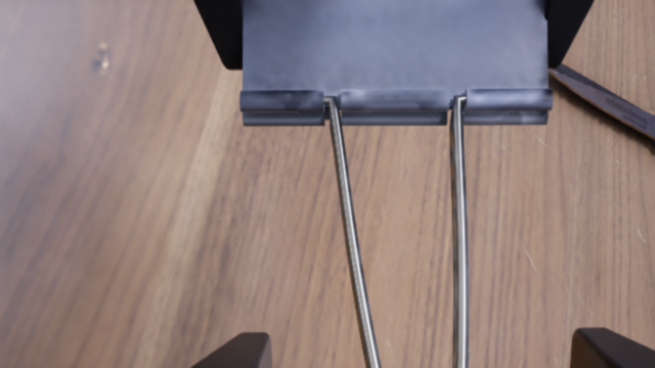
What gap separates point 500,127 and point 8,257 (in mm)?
245

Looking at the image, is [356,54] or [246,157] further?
[246,157]

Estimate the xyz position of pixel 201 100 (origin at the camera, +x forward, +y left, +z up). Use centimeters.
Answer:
(31.6, 5.1, 3.3)

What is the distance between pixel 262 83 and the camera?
0.429 feet

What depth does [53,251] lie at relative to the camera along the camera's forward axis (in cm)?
27.0

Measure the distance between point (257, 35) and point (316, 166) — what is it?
0.206 m

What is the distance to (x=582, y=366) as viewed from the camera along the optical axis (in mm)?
102

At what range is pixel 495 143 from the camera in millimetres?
397

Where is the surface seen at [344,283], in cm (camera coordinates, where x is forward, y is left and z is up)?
(32.7, -0.7, -4.1)

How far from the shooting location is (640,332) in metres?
0.413

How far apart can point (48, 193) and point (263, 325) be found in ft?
0.306

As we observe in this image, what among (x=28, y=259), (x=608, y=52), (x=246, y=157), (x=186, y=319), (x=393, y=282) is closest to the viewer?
(x=28, y=259)

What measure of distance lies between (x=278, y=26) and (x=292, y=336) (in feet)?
0.645

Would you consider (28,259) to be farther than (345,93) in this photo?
Yes

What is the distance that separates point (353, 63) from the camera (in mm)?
131

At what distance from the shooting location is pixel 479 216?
0.377 metres

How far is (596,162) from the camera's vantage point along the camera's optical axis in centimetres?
43.3
